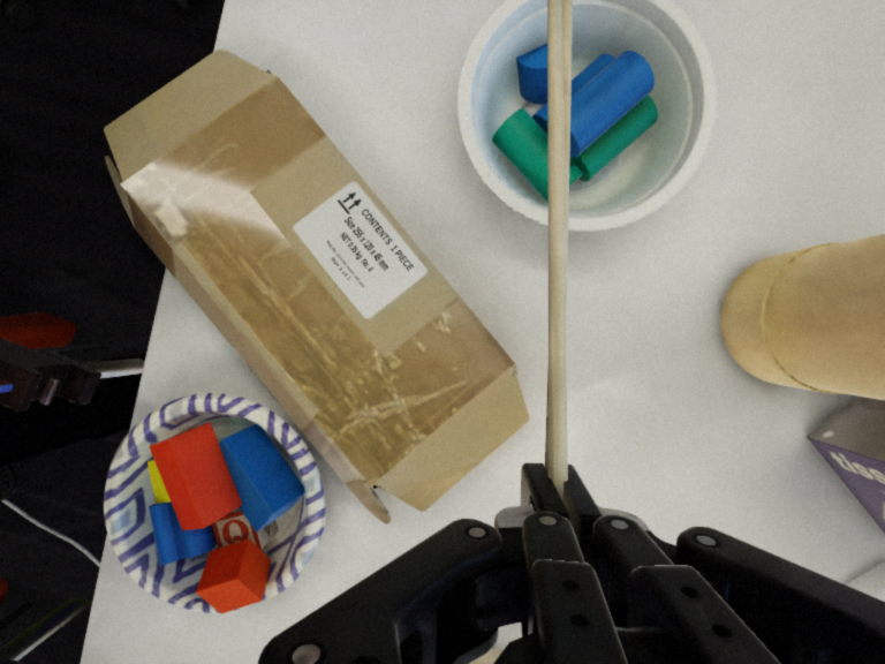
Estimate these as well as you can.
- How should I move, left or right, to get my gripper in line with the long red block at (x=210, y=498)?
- My answer: left.
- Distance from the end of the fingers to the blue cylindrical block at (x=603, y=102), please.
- roughly 232 mm
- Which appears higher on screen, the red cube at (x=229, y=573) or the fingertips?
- The fingertips are higher in the photo.
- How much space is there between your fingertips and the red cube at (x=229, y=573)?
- Looks like 239 mm.
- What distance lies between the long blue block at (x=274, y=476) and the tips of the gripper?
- 220 mm in a straight line.
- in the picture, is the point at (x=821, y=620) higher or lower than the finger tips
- In the picture, the point at (x=821, y=620) appears lower than the finger tips.
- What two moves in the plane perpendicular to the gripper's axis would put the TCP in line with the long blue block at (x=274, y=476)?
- Aligning the claw with the long blue block at (x=274, y=476) in the end effector's frame takes 154 mm left and 64 mm down.
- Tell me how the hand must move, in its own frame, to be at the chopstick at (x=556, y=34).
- 0 mm right, 152 mm up and 12 mm forward from the fingertips.
